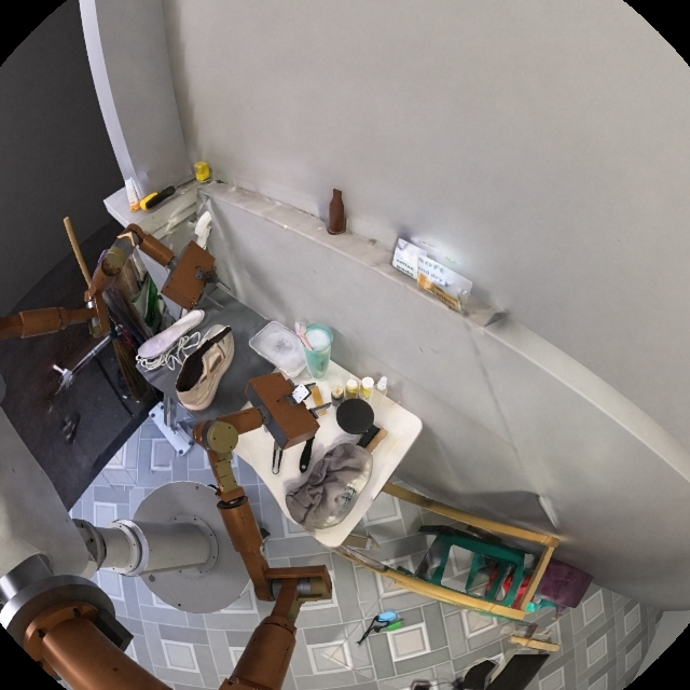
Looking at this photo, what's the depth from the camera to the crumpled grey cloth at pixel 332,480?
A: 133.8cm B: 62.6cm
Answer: B
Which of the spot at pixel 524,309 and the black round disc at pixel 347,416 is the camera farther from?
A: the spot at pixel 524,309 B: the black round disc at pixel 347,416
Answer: B
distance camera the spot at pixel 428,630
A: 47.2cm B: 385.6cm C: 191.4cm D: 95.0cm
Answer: D
